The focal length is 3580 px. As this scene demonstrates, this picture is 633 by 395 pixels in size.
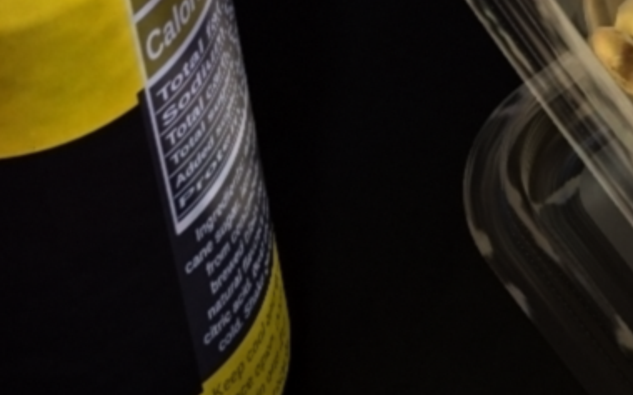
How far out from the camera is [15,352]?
0.461 m

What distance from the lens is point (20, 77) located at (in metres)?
0.411

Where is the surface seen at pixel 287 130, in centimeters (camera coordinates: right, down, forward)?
(-0.4, -1.0, 55.2)

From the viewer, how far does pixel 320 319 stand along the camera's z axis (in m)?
0.533

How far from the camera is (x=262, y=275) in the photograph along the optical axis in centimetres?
48.4

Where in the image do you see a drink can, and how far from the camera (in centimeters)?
[102, 319], 45.7 centimeters

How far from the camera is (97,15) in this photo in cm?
40.9

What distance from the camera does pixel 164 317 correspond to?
0.463 m

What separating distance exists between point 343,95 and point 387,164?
0.048 feet

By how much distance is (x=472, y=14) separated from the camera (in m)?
0.561

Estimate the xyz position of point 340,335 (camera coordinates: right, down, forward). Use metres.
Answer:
(0.004, 0.021, 0.531)

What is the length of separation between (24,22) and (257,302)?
3.60 inches

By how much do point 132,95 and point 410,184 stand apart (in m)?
0.126

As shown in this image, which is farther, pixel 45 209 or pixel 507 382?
pixel 507 382

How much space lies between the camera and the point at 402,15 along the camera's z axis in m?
0.562

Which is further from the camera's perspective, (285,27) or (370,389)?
(285,27)

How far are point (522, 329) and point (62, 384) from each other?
0.291ft

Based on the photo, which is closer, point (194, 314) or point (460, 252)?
point (194, 314)
